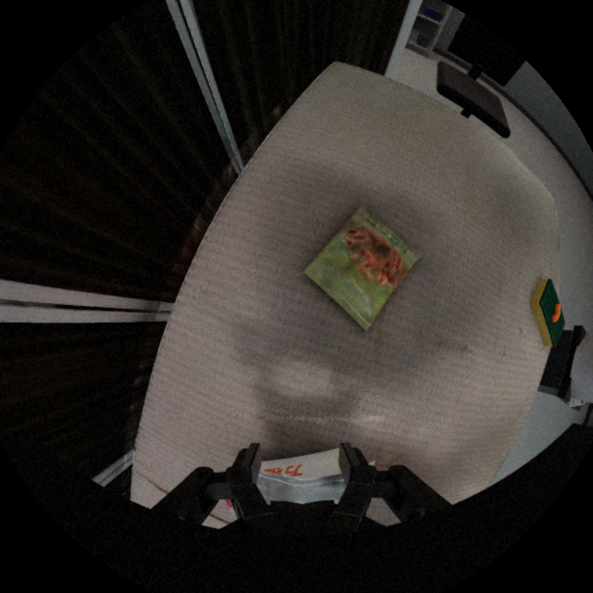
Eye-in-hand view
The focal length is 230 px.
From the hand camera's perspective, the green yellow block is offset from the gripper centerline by 0.112 m up.
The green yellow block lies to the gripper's right.
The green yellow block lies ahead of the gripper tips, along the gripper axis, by 0.056 m.
